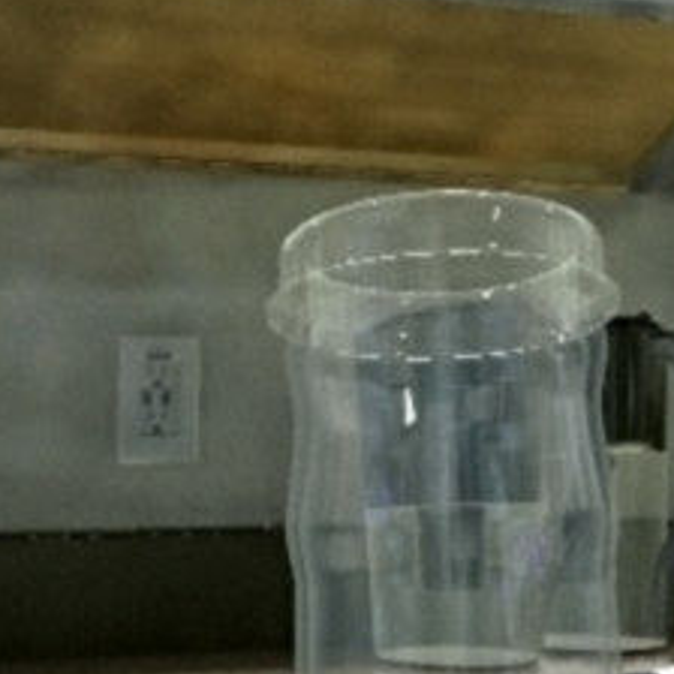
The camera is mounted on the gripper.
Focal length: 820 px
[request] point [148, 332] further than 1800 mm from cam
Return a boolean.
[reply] false
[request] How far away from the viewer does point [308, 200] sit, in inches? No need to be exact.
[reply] 32 in, roughly.
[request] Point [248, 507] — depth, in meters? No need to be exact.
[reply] About 0.75 m.
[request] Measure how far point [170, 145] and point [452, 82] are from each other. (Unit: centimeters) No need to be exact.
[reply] Around 27 cm.
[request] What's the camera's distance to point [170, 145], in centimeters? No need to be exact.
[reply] Maybe 80 cm.
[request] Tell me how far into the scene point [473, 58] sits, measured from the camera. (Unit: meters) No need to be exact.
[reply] The camera is 0.65 m from point [473, 58].
